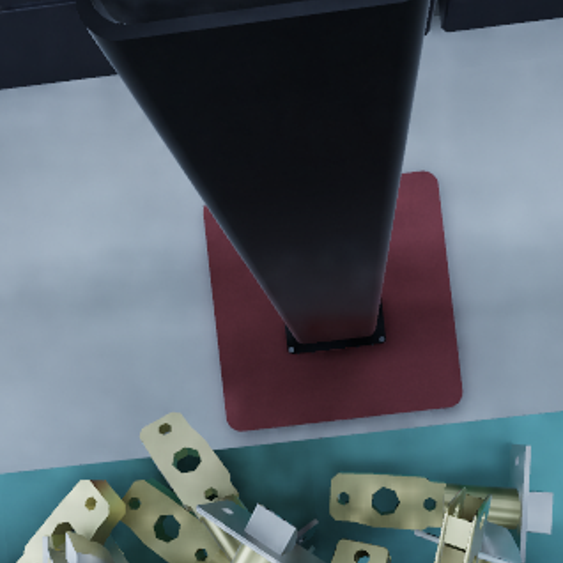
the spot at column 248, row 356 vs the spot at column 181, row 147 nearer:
The spot at column 181, row 147.
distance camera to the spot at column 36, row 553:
200 mm.
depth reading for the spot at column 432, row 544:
198 mm.
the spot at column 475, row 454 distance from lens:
209 mm.
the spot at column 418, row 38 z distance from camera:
277 mm.
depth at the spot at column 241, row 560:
162 mm.
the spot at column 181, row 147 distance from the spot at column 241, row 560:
251 mm.
